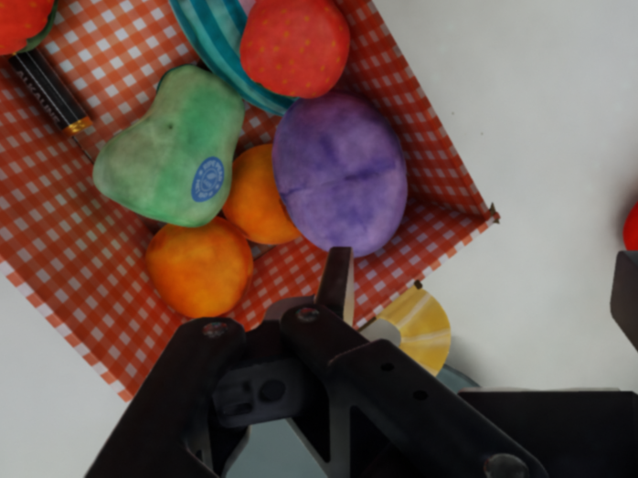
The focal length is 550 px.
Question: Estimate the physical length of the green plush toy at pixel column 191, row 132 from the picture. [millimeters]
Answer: about 77mm

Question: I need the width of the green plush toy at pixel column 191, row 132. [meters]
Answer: about 0.054m

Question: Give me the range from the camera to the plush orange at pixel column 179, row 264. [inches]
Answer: about 10.7in

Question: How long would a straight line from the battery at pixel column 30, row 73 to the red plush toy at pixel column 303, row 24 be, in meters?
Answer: about 0.143m

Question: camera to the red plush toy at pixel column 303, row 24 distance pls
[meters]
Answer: about 0.232m

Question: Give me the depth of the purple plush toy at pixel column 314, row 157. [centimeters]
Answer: about 25.1cm

